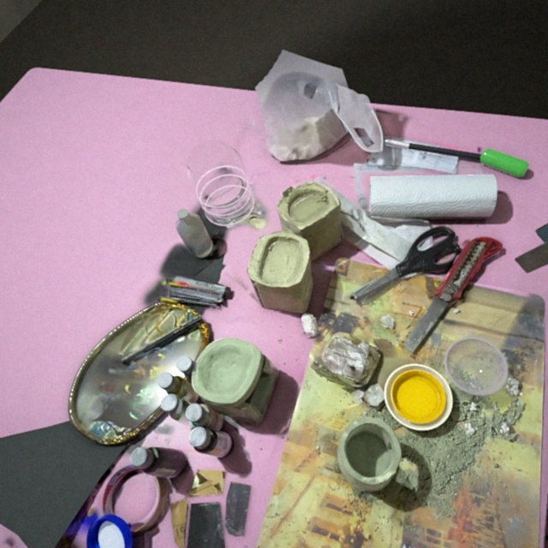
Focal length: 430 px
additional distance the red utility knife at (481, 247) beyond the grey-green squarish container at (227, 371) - 9cm
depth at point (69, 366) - 66cm
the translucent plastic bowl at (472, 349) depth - 57cm
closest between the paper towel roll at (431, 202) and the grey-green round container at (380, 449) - The grey-green round container
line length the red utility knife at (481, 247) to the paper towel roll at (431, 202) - 10cm
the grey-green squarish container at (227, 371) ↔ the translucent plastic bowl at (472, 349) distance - 33cm
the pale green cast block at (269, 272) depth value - 60cm
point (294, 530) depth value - 51cm
